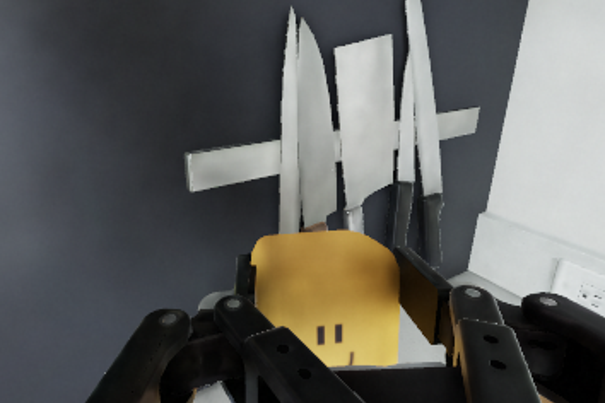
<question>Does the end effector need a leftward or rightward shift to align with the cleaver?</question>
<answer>Confirmed: right.</answer>
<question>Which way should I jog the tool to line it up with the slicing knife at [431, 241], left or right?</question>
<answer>For the slicing knife at [431, 241], it's right.</answer>
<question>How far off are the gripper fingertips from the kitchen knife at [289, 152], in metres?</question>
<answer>Close to 0.205 m.</answer>
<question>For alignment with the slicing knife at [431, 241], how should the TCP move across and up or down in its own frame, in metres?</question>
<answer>The gripper should go 0.222 m right and 0.118 m down.</answer>
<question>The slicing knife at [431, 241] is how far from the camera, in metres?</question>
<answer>Roughly 0.507 m from the viewpoint.</answer>
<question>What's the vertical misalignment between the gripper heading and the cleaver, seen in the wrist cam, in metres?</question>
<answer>Roughly 0.047 m up.</answer>
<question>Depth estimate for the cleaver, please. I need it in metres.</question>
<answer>0.400 m from the camera.</answer>
